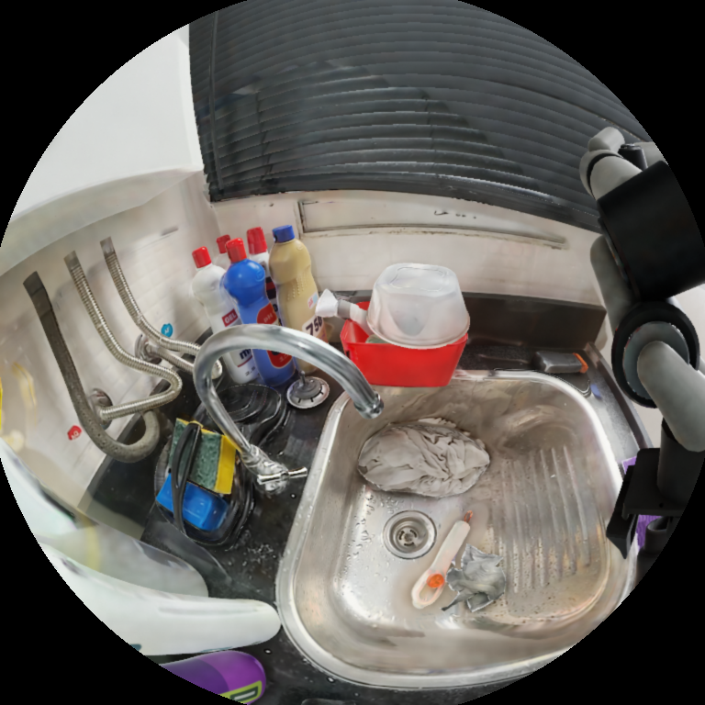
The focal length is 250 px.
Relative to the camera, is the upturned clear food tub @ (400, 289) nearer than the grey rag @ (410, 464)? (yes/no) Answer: yes
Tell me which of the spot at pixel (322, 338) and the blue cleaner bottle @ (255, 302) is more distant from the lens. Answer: the spot at pixel (322, 338)
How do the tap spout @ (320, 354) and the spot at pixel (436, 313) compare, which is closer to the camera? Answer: the tap spout @ (320, 354)
